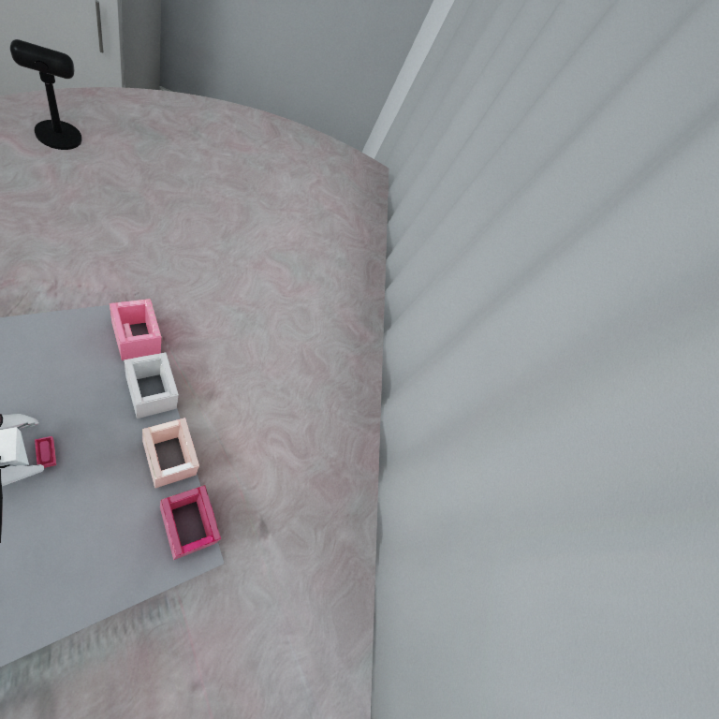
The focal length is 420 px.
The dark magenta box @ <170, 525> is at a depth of 453 mm.
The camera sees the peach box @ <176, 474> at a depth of 487 mm.
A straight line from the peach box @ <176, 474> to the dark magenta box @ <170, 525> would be 58 mm long.
